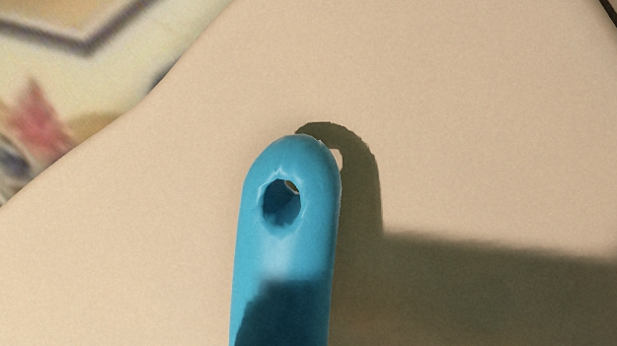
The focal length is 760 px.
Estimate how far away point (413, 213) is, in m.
0.205
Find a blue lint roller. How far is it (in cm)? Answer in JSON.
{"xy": [285, 298], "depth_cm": 18.6}
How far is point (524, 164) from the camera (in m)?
0.187
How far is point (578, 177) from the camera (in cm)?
18.5
